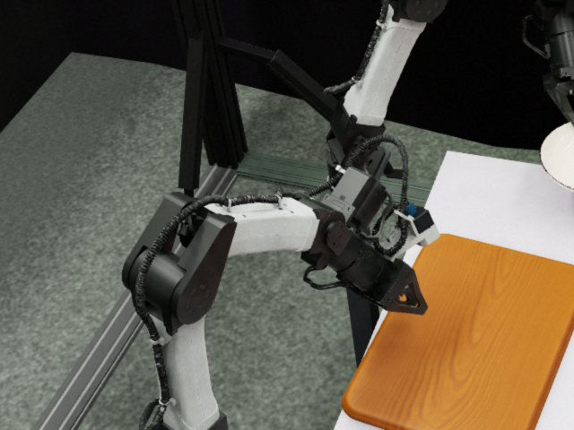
<question>Work out whether the point at column 193, row 245 or the point at column 269, row 414 is the more distant one.
1. the point at column 269, row 414
2. the point at column 193, row 245</question>
<answer>1.</answer>
<question>Please give distance of the point at column 72, row 300 from the point at column 269, row 414.
1. 0.4 ft
2. 1.2 ft
3. 2.0 ft
4. 0.7 ft</question>
<answer>3.</answer>
<question>What's the camera's distance to the point at column 329, row 375?
1. 8.1 ft
2. 5.6 ft</question>
<answer>1.</answer>
<question>Checking: how far is the point at column 193, row 245 from the point at column 288, row 378?
1. 4.1 ft
2. 2.0 ft</question>
<answer>1.</answer>
<question>What's the distance from my viewpoint to the point at column 328, row 178?
1. 6.3 ft
2. 3.4 ft</question>
<answer>1.</answer>
